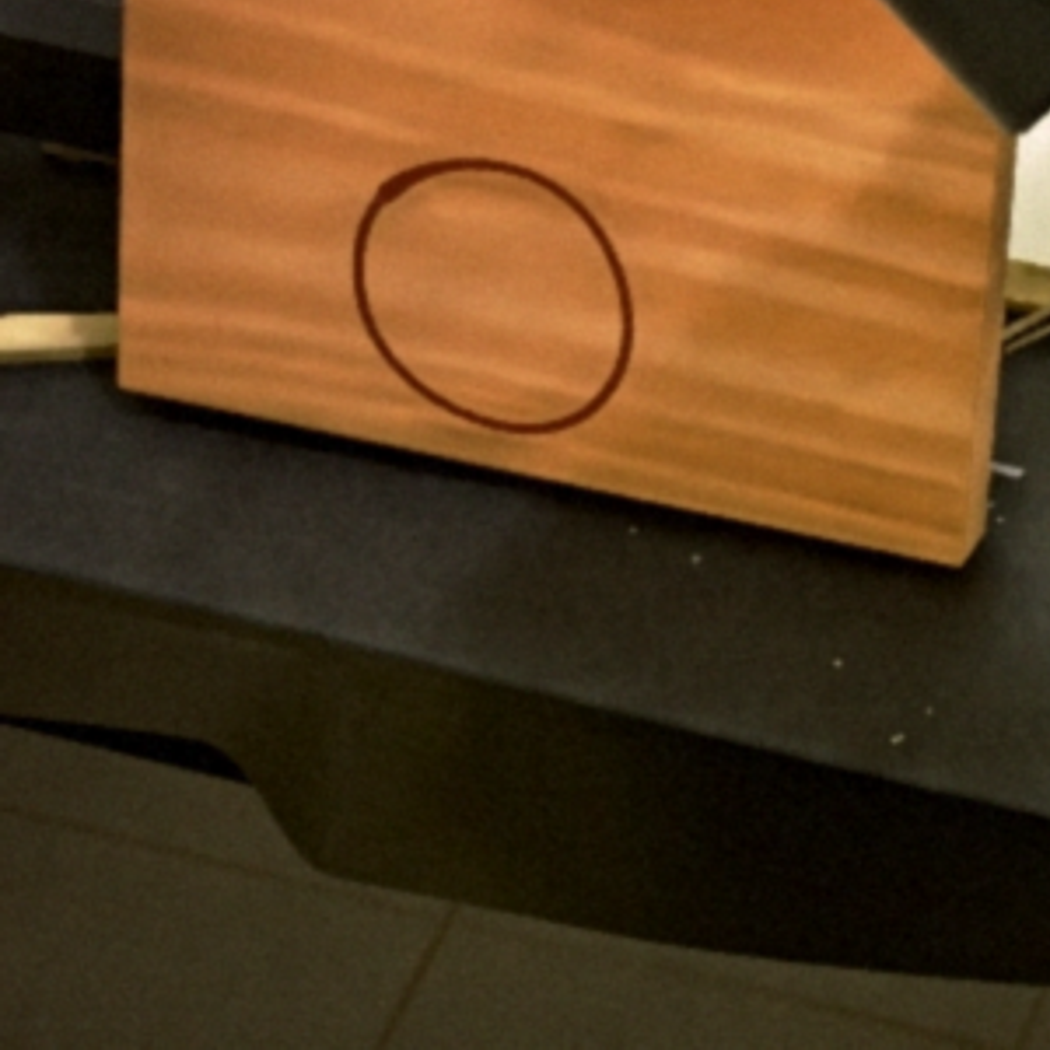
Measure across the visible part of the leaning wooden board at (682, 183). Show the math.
Physical span ≈ 25.4 cm
Edges: (123, 75), (1007, 246)
Span in pixels = √((1007 − 123)² + (246 − 75)²) = 900 px
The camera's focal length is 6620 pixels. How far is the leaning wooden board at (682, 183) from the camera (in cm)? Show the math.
Depth = focal length × physical span ÷ span in pixels = 6620 × 25.4 ÷ 900 = 186.8 cm
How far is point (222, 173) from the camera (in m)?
1.835
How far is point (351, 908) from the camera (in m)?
2.729
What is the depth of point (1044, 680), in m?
1.806
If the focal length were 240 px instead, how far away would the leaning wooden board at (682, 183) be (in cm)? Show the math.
Depth = focal length × physical span ÷ span in pixels = 240 × 25.4 ÷ 900 = 6.8 cm
